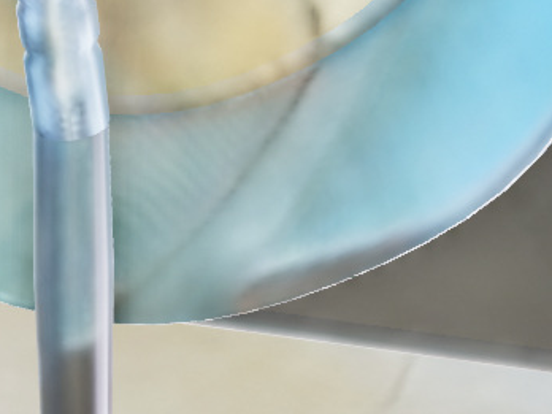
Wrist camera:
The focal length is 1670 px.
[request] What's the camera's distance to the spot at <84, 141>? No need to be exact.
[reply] 16 centimetres.
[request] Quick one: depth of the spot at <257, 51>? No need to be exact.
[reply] 18 centimetres.
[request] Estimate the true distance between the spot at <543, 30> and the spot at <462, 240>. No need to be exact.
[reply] 6 centimetres.
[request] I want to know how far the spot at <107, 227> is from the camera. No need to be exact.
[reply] 16 centimetres.
